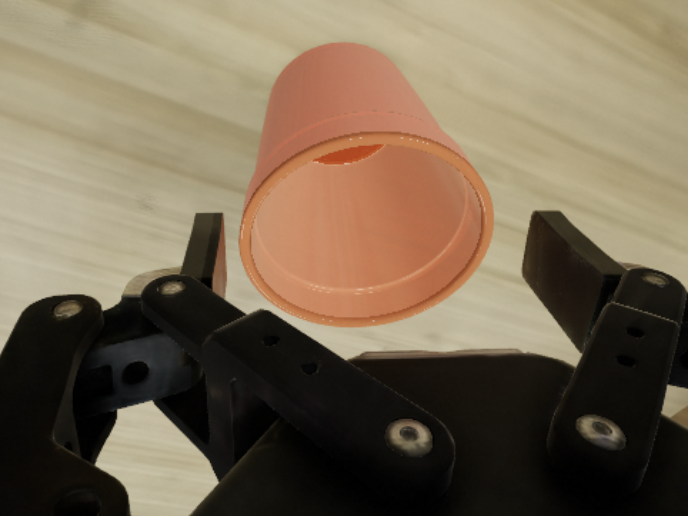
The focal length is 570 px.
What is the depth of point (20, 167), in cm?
24.1
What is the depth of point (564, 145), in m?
0.254
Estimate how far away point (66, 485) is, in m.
0.070
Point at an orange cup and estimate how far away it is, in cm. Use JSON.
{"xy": [391, 223], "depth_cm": 21.7}
